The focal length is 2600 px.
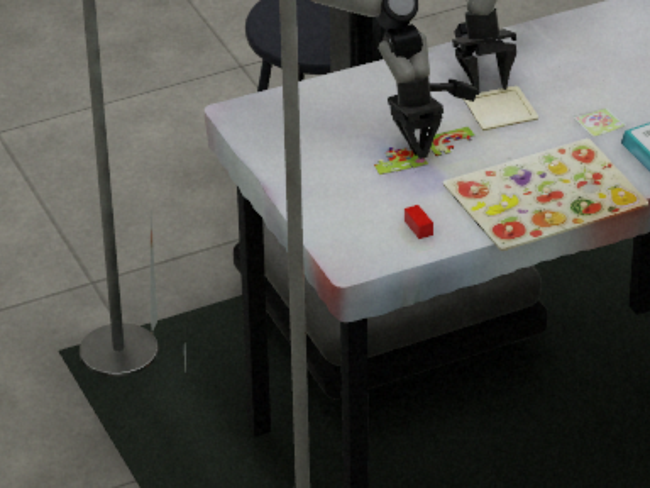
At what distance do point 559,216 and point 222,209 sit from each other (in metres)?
1.411

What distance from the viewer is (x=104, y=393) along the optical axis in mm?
5144

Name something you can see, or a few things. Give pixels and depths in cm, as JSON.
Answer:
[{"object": "beige fruit puzzle board", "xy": [574, 166], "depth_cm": 446.0}, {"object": "small green snail card", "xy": [598, 121], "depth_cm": 457.4}, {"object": "red block", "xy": [413, 219], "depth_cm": 431.6}, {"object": "beige wooden puzzle board", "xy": [505, 102], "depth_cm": 462.2}]

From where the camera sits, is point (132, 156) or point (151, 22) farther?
point (151, 22)

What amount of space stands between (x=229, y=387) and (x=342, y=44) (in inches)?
28.41

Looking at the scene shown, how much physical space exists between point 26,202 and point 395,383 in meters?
1.003

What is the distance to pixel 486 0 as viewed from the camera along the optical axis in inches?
179.93

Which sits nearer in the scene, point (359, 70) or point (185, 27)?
point (359, 70)

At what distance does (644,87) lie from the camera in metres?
4.657

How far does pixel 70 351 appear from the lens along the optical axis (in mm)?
5248

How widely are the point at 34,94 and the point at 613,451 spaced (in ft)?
5.709

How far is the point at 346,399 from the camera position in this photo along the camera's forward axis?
4.449 m

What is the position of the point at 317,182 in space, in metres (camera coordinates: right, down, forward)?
(-0.013, -0.106, 4.449)

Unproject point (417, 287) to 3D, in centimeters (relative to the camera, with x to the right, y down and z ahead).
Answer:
(15.2, 7.1, 429.2)

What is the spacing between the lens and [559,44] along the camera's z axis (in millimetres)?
4770

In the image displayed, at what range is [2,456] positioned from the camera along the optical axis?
5.010 m

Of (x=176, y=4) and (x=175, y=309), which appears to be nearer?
(x=175, y=309)

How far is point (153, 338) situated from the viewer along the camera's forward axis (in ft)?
17.272
